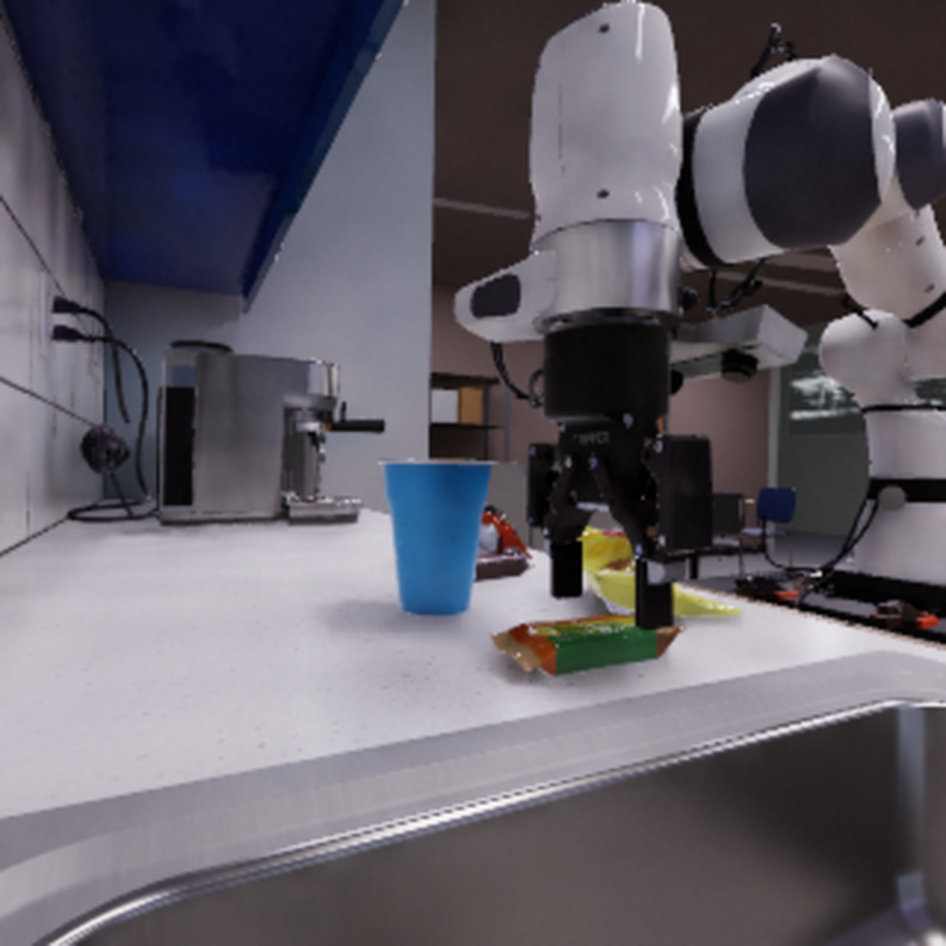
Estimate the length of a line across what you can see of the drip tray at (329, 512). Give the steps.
Real size ≈ 12.2 cm
Edge pixels: (289, 509), (359, 509)
Size in the image = 359 − 289 = 70 px
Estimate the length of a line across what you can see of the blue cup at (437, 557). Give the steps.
Real size ≈ 11.6 cm
Edge pixels: (437, 461), (437, 614)
Size in the image = 614 − 461 = 153 px
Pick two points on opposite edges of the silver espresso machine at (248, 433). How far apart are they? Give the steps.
Real size ≈ 28.6 cm
Edge pixels: (244, 522), (252, 355)
Size in the image = √((252 − 244)² + (522 − 355)²) = 167 px
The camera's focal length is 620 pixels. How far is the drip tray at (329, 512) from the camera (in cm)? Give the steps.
Distance = focal length × real size / size in the image = 620 × 12.2 / 70 = 108.1 cm
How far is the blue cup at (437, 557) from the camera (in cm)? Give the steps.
Distance = focal length × real size / size in the image = 620 × 11.6 / 153 = 47.0 cm
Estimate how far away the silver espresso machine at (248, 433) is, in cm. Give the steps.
Distance = focal length × real size / size in the image = 620 × 28.6 / 167 = 106.2 cm
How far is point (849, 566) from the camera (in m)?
0.937
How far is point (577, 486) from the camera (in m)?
0.378
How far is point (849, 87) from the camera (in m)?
0.324
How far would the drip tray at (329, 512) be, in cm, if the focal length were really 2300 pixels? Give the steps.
Distance = focal length × real size / size in the image = 2300 × 12.2 / 70 = 400.9 cm
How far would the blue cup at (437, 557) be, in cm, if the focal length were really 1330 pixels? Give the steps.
Distance = focal length × real size / size in the image = 1330 × 11.6 / 153 = 100.8 cm
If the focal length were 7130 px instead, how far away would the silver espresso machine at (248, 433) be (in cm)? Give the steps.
Distance = focal length × real size / size in the image = 7130 × 28.6 / 167 = 1221.1 cm
